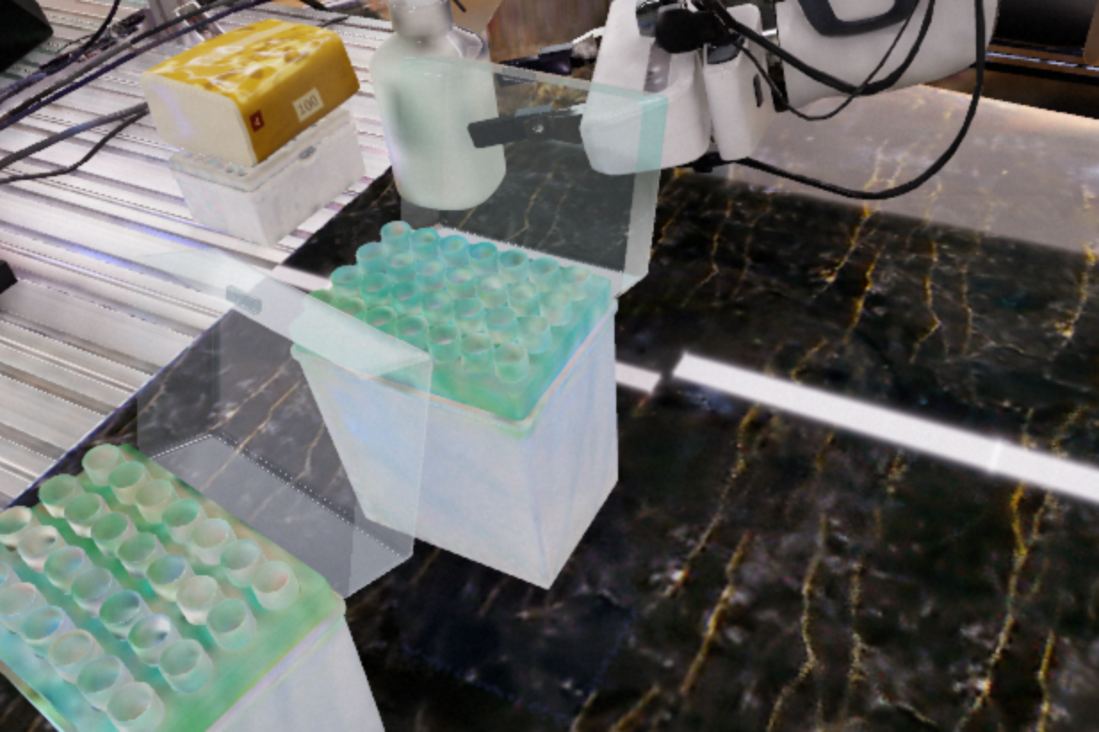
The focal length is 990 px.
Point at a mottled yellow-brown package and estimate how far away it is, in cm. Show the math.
Pixel: (312, 72)
Edge pixels: (160, 136), (345, 48)
Apparent size = sqrt((345 - 160)**2 + (136 - 48)**2) = 205 px
Actual size ~ 14.6 cm
Depth = focal length * actual size / apparent size = 990 * 14.6 / 205 = 70.5 cm
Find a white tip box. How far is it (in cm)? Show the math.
Pixel: (325, 145)
Edge pixels: (185, 200), (363, 163)
Apparent size = sqrt((363 - 185)**2 + (200 - 163)**2) = 182 px
Actual size ~ 13.6 cm
Depth = focal length * actual size / apparent size = 990 * 13.6 / 182 = 74.0 cm
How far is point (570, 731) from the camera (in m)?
0.44
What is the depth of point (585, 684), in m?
0.45
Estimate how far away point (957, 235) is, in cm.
67.5
